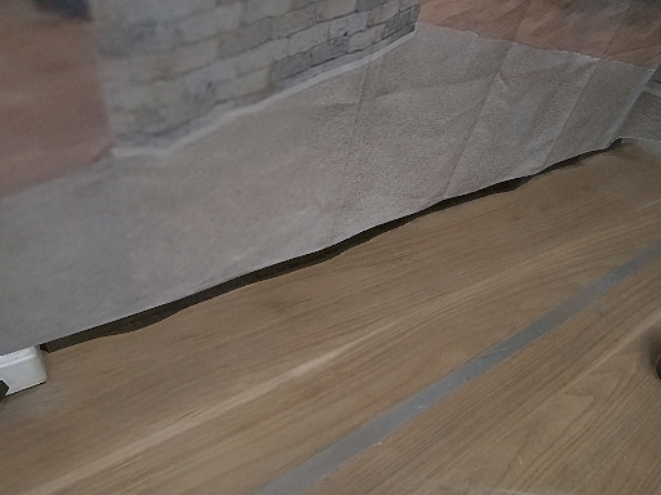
Point (x=402, y=357) or point (x=207, y=208): which one is nearer the camera?
=> Point (x=207, y=208).
Not the pixel distance, the real one: how far is point (x=98, y=226) from point (x=229, y=74)?
=> 16.1 centimeters.
I'd like to know the distance between point (x=581, y=360) and point (x=402, y=357).
=> 25.0 centimeters.
Relative to the camera, is point (x=3, y=415) nearer than point (x=437, y=422)?
=> Yes.
Point (x=581, y=360): how much farther than point (x=229, y=74)?
=> 24.8 centimeters.
Give an estimate of the distance between point (x=437, y=422) and point (x=207, y=208).
=> 33.1 centimeters.
